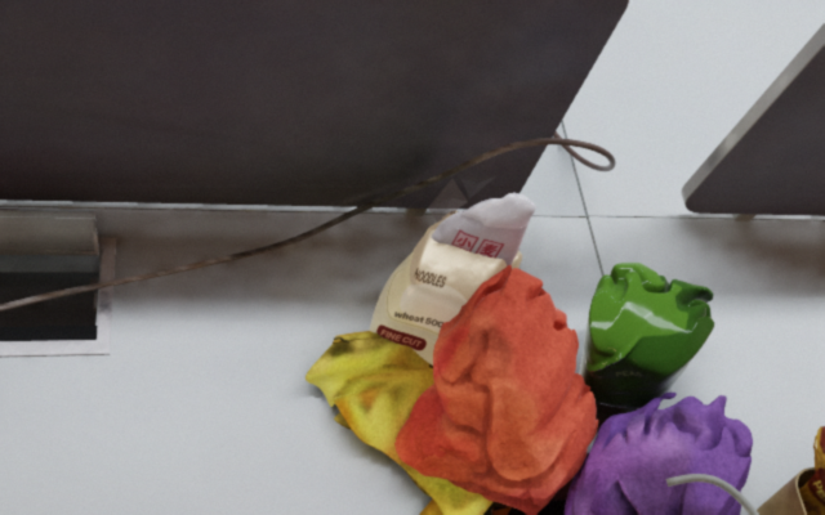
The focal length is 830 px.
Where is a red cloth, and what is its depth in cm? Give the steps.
Position in the image: (484, 437)
Endpoints: (473, 492), (551, 298)
Span in pixels = sqrt((551 - 473)**2 + (492 - 298)**2) = 209 px
Physical span ~ 18.2 cm
Depth = focal length * physical span / span in pixels = 830 * 18.2 / 209 = 72.3 cm
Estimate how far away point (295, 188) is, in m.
0.811
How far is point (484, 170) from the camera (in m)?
0.823
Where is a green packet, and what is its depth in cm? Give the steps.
Position in the image: (643, 316)
Endpoints: (618, 406), (666, 278)
Span in pixels = sqrt((666 - 618)**2 + (406 - 278)**2) = 137 px
Physical span ~ 13.0 cm
Depth = focal length * physical span / span in pixels = 830 * 13.0 / 137 = 78.8 cm
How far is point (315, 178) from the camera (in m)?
0.800
